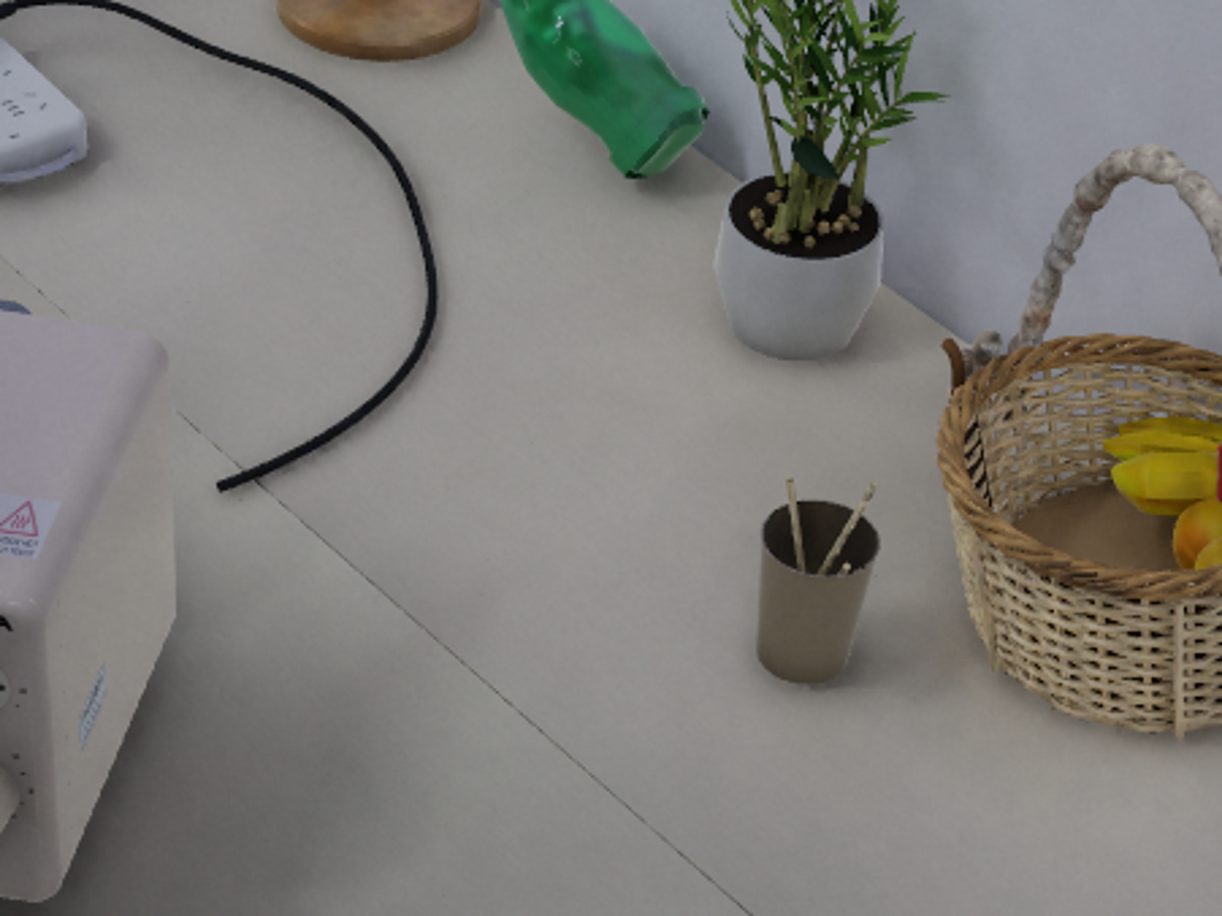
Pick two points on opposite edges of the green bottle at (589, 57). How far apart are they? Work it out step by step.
Actual span ≈ 6.2 cm
Edges: (548, 97), (630, 19)
Apparent span = √((630 - 548)² + (97 - 19)²) = 113 px
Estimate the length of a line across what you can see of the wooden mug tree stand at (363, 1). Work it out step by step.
Actual span ≈ 12.0 cm
Edges: (276, 1), (481, 1)
Apparent span = 481 - 276 = 205 px
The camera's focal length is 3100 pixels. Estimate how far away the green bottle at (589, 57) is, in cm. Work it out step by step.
Depth = focal length × actual span / apparent span = 3100 × 6.2 / 113 = 170.1 cm
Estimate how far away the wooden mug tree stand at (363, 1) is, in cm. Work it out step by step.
Depth = focal length × actual span / apparent span = 3100 × 12.0 / 205 = 181.5 cm
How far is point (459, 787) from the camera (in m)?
1.335
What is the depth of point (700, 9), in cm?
170.5
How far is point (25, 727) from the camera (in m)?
1.172
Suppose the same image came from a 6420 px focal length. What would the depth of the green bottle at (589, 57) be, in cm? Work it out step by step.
Depth = focal length × actual span / apparent span = 6420 × 6.2 / 113 = 352.2 cm
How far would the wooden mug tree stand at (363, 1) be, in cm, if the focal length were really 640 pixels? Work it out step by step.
Depth = focal length × actual span / apparent span = 640 × 12.0 / 205 = 37.5 cm
